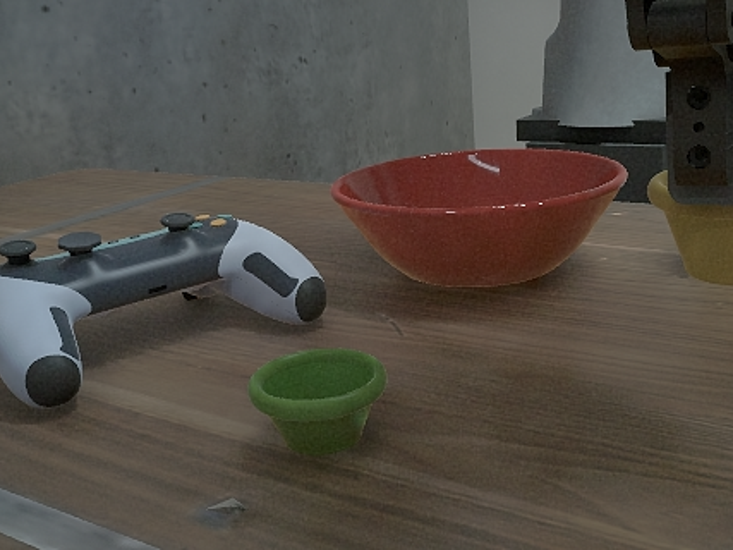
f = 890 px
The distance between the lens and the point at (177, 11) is 1088 mm.
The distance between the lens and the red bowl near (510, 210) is 422 mm.
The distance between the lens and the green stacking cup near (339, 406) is 302 mm.
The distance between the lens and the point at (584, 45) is 870 mm.
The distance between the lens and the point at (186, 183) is 853 mm.
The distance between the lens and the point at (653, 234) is 554 mm.
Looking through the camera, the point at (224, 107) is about 1167 mm away.
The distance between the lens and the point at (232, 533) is 277 mm.
